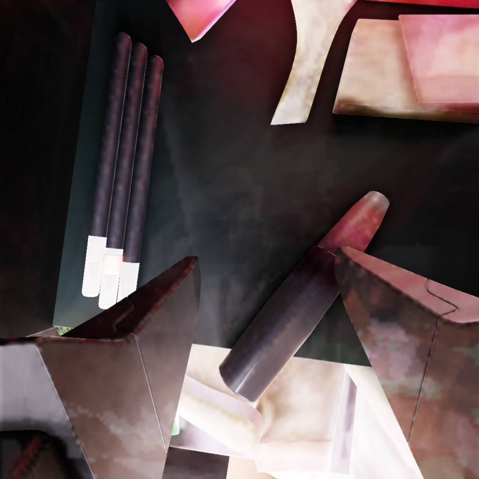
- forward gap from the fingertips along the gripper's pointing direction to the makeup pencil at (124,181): 6 cm.
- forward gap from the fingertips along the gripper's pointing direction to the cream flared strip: 6 cm.
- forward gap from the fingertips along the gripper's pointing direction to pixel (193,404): 14 cm.
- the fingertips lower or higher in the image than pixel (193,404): Higher.
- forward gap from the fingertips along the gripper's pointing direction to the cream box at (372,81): 7 cm.
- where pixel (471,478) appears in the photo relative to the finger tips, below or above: Below.
